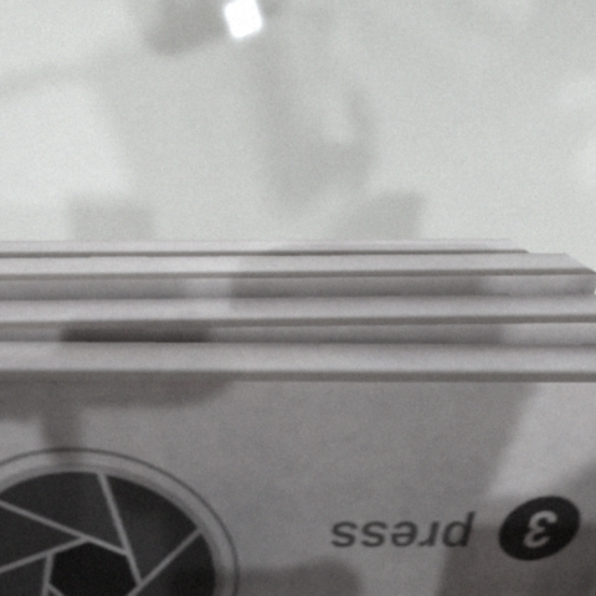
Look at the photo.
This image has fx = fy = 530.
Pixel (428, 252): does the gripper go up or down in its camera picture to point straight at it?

Up.

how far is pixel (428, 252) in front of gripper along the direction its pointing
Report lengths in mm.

Approximately 6 mm.

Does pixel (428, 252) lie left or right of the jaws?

Right.

